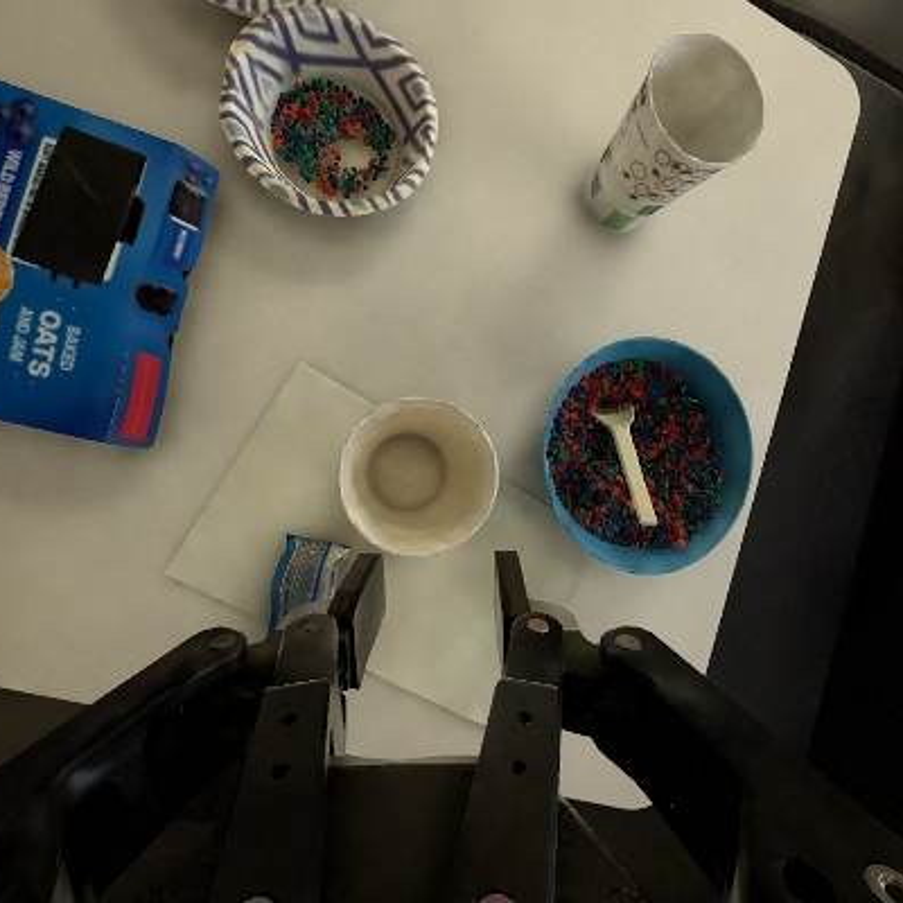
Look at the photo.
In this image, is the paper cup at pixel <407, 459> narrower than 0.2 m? Yes
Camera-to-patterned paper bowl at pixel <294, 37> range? 0.316 m
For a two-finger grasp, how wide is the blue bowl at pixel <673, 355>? 0.171 m
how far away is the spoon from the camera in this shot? 0.336 m
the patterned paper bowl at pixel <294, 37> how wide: 0.147 m
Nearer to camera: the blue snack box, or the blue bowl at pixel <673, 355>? The blue snack box
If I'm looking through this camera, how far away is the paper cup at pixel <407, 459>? 0.346 m
